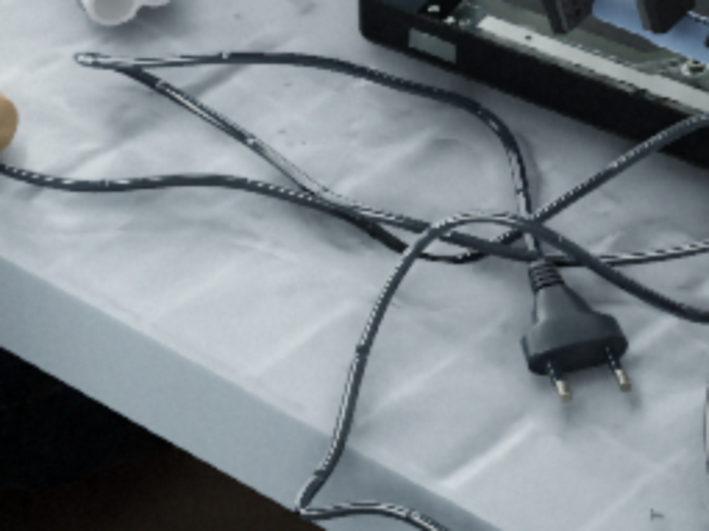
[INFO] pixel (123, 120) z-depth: 122.2 cm
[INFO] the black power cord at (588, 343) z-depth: 111.5 cm
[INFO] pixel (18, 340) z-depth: 118.9 cm
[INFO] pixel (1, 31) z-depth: 126.2 cm
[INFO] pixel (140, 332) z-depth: 114.1 cm
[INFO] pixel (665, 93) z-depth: 118.9 cm
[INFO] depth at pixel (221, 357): 113.2 cm
